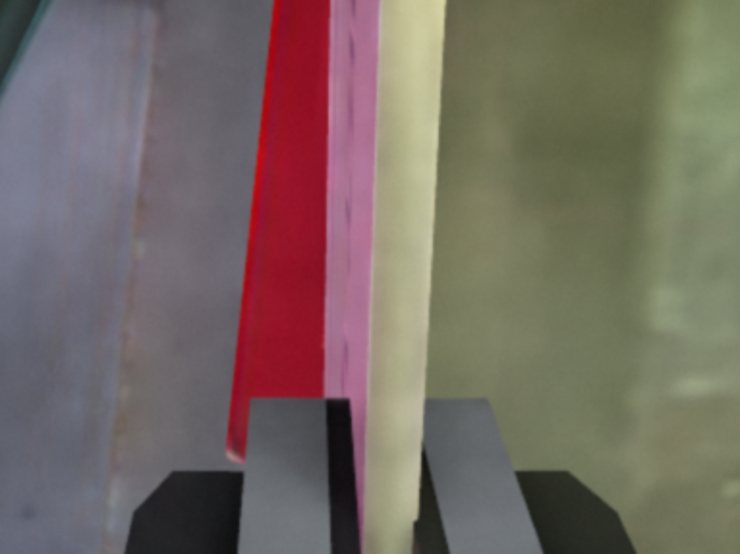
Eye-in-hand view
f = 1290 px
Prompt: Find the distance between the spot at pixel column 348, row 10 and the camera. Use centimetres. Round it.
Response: 9 centimeters

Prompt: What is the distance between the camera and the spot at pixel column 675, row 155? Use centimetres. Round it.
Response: 12 centimeters

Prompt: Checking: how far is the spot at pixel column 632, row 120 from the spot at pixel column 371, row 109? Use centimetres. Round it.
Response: 5 centimeters

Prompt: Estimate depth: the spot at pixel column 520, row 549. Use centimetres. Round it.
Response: 7 centimeters

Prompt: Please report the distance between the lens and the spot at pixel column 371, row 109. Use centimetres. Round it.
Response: 7 centimeters

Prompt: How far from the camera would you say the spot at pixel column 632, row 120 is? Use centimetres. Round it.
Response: 11 centimeters

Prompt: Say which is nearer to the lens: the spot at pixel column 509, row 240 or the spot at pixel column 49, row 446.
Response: the spot at pixel column 509, row 240

